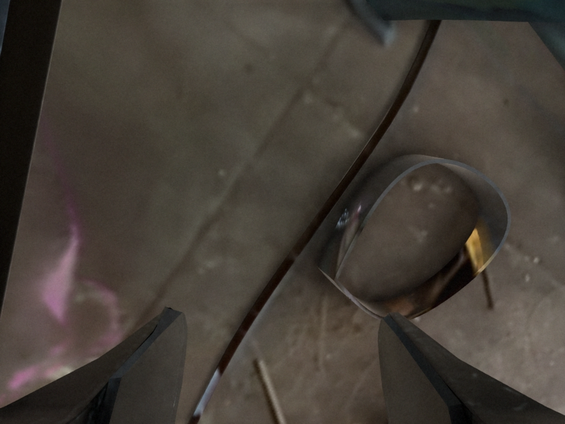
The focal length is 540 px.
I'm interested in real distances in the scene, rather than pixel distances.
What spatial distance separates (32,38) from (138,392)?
0.093m

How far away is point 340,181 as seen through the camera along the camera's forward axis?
36.7cm

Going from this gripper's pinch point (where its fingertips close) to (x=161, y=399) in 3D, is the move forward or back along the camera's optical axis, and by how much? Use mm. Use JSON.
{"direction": "back", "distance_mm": 20}

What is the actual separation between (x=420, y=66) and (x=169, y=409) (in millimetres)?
291

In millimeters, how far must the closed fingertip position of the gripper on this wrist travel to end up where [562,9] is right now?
176

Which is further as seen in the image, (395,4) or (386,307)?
(386,307)

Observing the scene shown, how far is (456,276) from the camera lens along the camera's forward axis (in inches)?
15.36

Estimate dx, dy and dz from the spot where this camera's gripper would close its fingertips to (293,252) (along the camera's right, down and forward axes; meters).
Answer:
(0.008, 0.002, 0.229)

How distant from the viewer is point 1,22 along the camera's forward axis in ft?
0.500

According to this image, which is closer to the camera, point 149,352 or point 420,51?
point 149,352

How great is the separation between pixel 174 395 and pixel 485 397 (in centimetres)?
7.6

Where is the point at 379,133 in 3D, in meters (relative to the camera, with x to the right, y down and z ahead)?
(0.065, -0.052, 0.360)

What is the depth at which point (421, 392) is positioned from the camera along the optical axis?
10.1 centimetres

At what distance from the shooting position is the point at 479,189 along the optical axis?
1.252 feet

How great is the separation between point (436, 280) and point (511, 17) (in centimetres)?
20.7

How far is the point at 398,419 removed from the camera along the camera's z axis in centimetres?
12.3

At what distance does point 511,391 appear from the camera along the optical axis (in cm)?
8.9

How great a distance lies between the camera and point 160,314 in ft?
0.442

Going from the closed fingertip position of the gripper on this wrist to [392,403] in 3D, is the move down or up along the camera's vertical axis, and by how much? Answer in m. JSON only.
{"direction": "down", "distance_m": 0.021}

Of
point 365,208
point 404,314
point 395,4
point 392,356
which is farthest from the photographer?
point 404,314

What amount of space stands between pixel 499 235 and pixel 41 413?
13.86 inches

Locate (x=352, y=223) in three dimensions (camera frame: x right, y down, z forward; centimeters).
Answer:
(4.7, 0.7, 35.7)

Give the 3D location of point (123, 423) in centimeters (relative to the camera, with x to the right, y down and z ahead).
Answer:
(-2.7, 3.6, 9.3)

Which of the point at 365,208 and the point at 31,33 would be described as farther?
the point at 365,208

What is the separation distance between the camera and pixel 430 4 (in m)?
0.291

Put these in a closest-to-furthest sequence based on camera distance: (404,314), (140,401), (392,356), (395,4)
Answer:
(140,401) < (392,356) < (395,4) < (404,314)

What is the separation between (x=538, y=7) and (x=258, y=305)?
24.4 centimetres
